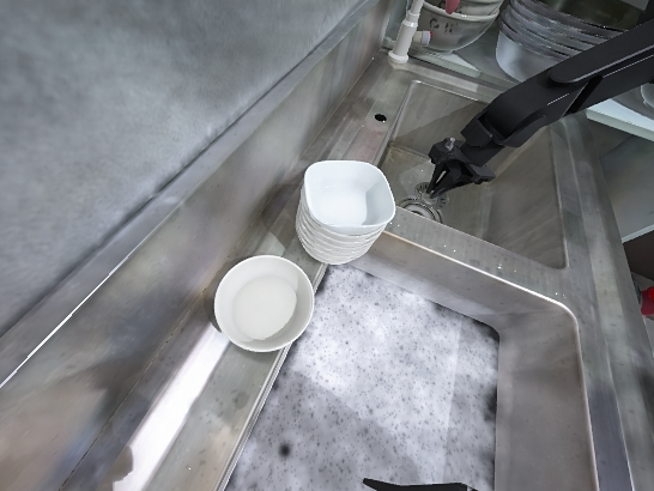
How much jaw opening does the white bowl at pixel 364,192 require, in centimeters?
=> 8.6 centimetres
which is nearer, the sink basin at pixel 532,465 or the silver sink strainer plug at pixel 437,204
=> The sink basin
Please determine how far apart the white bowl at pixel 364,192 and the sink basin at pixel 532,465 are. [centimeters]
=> 35.9 centimetres
